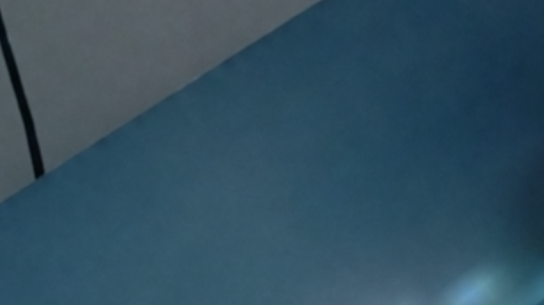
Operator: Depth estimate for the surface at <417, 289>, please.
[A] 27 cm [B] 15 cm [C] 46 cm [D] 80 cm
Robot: D
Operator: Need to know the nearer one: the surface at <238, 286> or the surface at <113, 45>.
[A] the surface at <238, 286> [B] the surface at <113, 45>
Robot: A
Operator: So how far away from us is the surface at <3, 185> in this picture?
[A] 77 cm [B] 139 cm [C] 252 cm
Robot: B
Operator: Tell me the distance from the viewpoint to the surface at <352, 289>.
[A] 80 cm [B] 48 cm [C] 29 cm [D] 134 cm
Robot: A
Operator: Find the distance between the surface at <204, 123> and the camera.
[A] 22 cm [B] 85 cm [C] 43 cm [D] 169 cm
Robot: B
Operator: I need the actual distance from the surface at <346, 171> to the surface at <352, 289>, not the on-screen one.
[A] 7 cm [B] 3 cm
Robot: A
